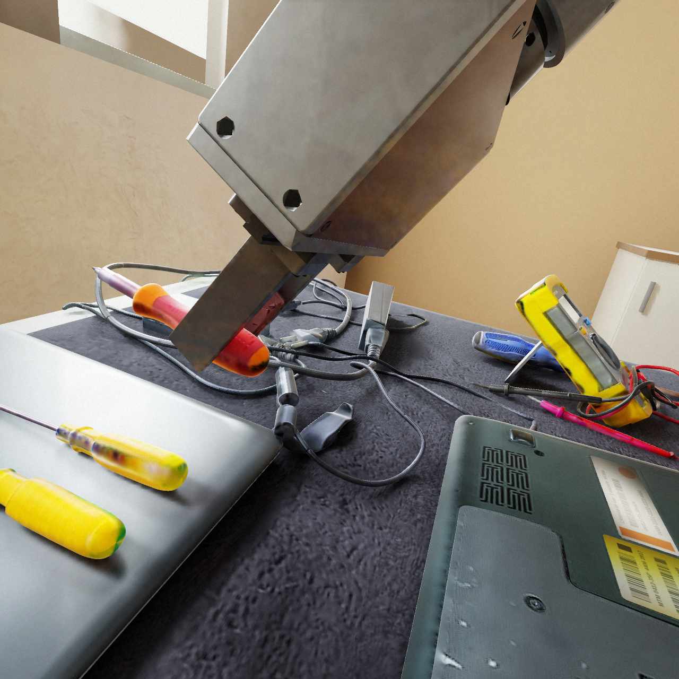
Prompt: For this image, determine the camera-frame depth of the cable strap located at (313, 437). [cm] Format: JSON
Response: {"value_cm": 26.7}

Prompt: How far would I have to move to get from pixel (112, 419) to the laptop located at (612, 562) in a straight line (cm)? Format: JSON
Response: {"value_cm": 24.9}

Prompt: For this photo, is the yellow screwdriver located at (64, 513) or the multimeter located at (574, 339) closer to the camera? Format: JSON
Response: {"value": "yellow screwdriver"}

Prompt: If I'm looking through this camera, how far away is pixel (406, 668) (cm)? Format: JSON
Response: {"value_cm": 13.7}

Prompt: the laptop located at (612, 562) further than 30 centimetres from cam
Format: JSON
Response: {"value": false}

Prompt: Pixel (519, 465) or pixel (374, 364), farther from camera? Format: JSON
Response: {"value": "pixel (374, 364)"}

